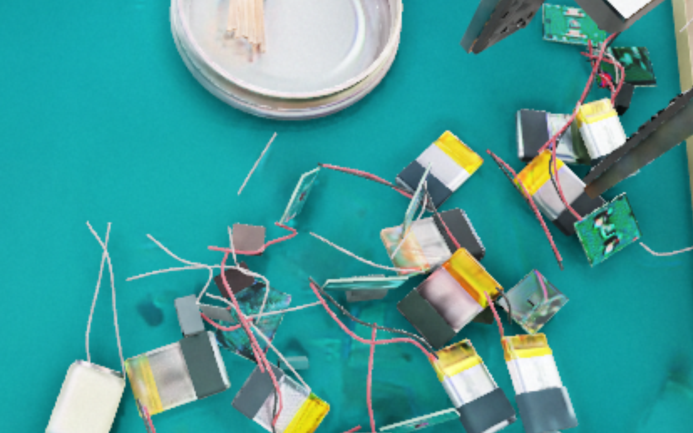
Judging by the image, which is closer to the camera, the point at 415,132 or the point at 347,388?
the point at 347,388

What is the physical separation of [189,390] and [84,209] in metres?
0.08

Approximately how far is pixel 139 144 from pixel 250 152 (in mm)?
42

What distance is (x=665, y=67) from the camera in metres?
0.35

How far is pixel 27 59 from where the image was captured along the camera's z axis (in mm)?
301

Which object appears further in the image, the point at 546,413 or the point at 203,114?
the point at 203,114

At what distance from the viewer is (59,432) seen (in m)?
0.25

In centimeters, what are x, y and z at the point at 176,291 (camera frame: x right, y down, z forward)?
(-6.0, 2.7, 28.1)

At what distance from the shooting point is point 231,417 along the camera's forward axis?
10.65 inches

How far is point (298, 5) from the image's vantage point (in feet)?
1.08

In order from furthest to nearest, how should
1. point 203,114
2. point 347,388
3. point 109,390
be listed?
point 203,114 > point 347,388 > point 109,390

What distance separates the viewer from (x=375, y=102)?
0.32 m

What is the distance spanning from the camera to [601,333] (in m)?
0.31

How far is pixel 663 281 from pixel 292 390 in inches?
5.74

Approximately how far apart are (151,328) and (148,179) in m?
0.06

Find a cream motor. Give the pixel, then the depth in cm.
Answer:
(74,430), 24.7 cm

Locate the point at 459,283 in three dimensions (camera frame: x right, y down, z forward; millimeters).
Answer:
(38, 23, 287)

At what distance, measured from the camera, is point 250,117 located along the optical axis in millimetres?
310
